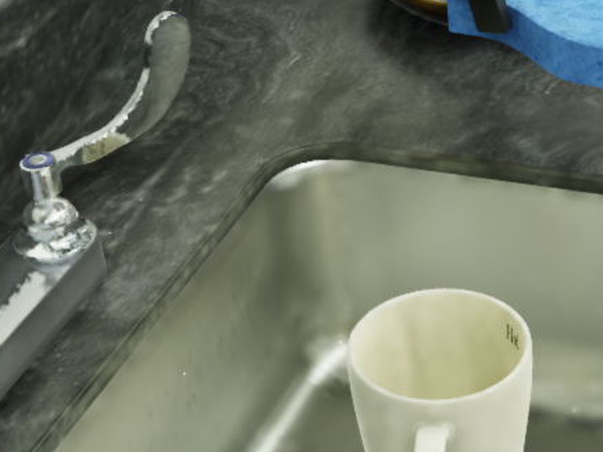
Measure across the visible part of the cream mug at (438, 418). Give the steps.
Actual size: about 8.5 cm
Edge pixels: (357, 418), (527, 418)
Size in pixels = 527 - 357 = 170 px
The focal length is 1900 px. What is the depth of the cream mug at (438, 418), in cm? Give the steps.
Distance = focal length * actual size / size in pixels = 1900 * 8.5 / 170 = 95.0 cm
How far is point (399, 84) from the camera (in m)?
1.110
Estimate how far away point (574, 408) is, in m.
1.075
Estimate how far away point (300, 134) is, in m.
1.066
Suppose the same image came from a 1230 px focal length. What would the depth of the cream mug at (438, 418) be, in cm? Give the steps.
Distance = focal length * actual size / size in pixels = 1230 * 8.5 / 170 = 61.5 cm
